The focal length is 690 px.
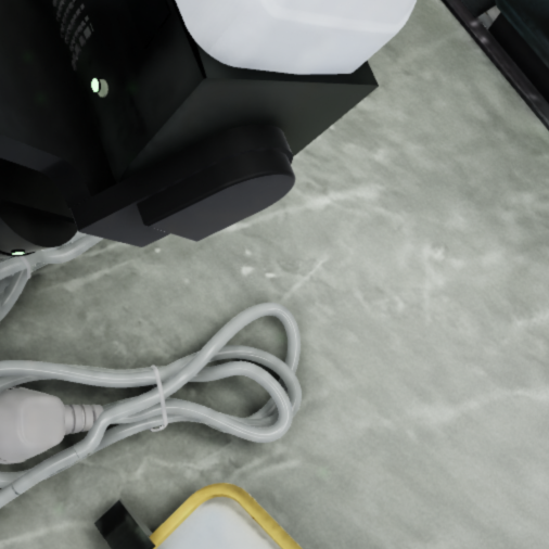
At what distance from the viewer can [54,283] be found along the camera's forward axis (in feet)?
1.183

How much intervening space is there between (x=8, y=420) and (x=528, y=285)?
28.7cm

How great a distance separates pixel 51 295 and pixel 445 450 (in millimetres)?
224

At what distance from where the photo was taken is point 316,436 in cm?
35.9

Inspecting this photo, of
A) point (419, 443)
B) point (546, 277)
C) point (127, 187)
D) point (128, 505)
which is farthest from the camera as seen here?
point (546, 277)

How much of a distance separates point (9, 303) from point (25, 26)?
17.7 centimetres

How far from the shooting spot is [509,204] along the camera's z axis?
411mm

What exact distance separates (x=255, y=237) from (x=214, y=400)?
0.092 meters

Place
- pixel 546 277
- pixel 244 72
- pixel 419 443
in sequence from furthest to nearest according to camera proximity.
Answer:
1. pixel 546 277
2. pixel 419 443
3. pixel 244 72

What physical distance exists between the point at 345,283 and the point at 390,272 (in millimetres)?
27

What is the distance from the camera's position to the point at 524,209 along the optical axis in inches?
16.20

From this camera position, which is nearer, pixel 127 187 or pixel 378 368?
pixel 127 187

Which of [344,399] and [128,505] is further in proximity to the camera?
[344,399]

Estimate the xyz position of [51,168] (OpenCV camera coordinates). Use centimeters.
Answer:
(-5.5, -2.6, 17.2)

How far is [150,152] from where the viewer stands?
16.4 centimetres

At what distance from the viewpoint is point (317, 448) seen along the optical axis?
0.358 m

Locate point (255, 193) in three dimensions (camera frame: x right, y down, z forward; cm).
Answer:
(-0.5, -2.1, 18.0)

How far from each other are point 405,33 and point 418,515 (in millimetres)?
288

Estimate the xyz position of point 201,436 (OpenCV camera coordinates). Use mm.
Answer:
(-37, 83, 351)

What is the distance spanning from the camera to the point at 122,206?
0.566 feet

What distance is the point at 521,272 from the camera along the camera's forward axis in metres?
0.401

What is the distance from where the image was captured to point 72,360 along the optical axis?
0.352 m
